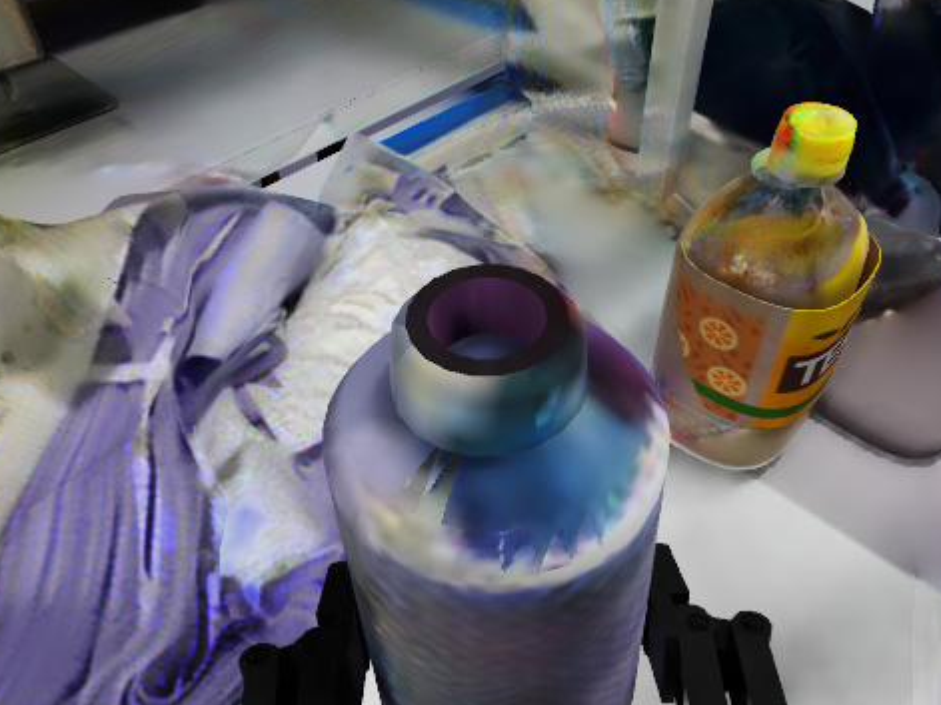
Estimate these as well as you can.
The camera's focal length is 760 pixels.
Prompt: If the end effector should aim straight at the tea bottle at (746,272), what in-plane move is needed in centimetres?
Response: 12.8 centimetres right; 0.6 centimetres up

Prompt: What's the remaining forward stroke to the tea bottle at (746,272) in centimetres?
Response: 20.4 centimetres

